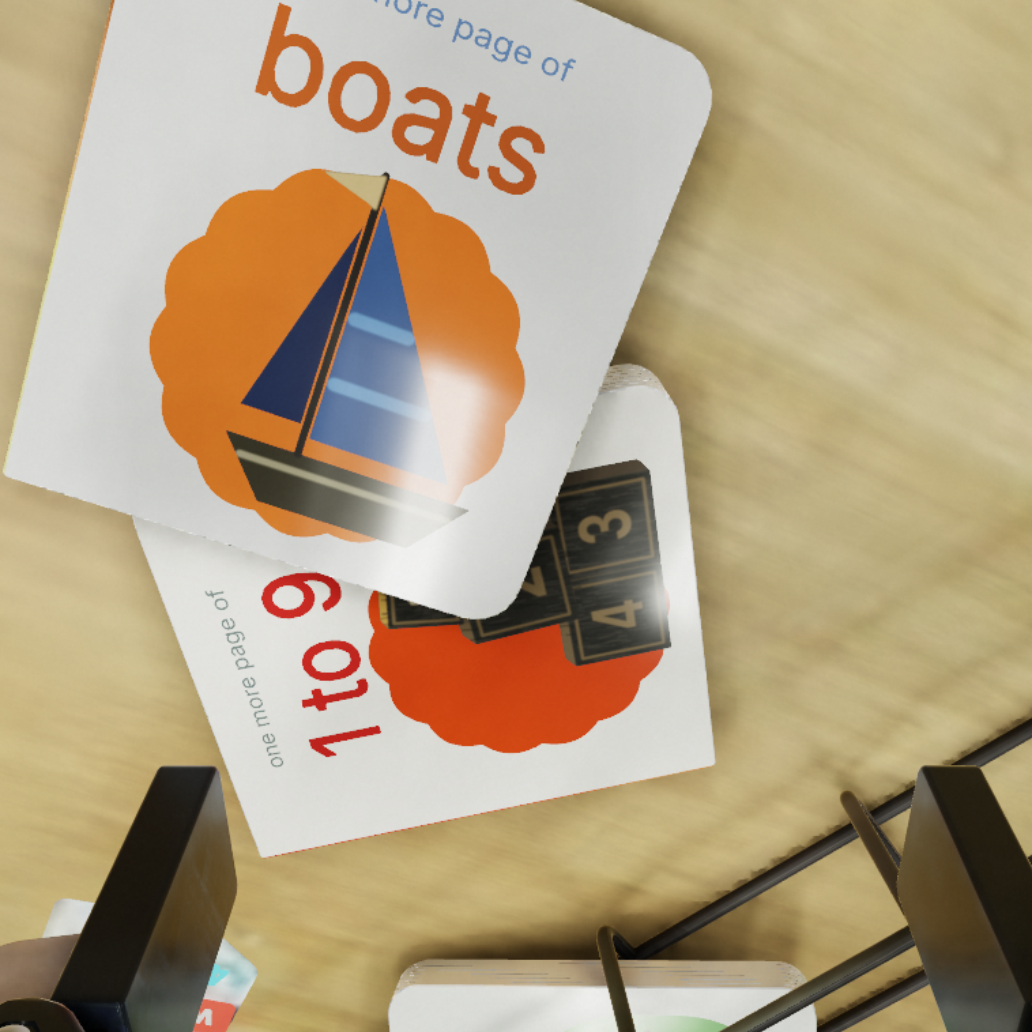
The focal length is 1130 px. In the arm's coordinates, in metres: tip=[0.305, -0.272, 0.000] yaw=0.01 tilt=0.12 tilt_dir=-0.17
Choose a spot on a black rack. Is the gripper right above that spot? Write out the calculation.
Black rack: at (852, 967)
Where the gripper would land: (516, 549)
Offset right in the image ≈ 0.061 m
Offset up in the image ≈ -0.075 m
Image right, in the arm's axes = (cos(yaw), sin(yaw)) = (cos(0.01), sin(0.01)) = (1.000, 0.010)
Image up, in the arm's axes = (-sin(yaw), cos(yaw)) = (-0.010, 1.000)
Move = offset right × image right + offset up × image up = 0.061 × (1.000, 0.010) + (-0.075) × (-0.010, 1.000) = (0.062, -0.074) m
Target = tip + move = (0.305, -0.272) + (0.062, -0.074) = (0.367, -0.346) m
Distance to move = √(0.062² + (-0.074)²) = 0.097 m
Lined up (within 0.02 m)? 0.097 ≥ 0.02, so no
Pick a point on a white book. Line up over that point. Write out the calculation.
White book: at (338, 221)
Where the gripper would land: (516, 549)
Offset right in the image ≈ -0.028 m
Offset up in the image ≈ 0.061 m
Image right, in the arm's axes = (cos(yaw), sin(yaw)) = (cos(0.01), sin(0.01)) = (1.000, 0.010)
Image up, in the arm's axes = (-sin(yaw), cos(yaw)) = (-0.010, 1.000)
Move = offset right × image right + offset up × image up = -0.028 × (1.000, 0.010) + 0.061 × (-0.010, 1.000) = (-0.029, 0.061) m
Target = tip + move = (0.305, -0.272) + (-0.029, 0.061) = (0.276, -0.211) m
Distance to move = √((-0.029)² + 0.061²) = 0.068 m
Already lined up (within 0.02 m)? 0.068 ≥ 0.02, so no
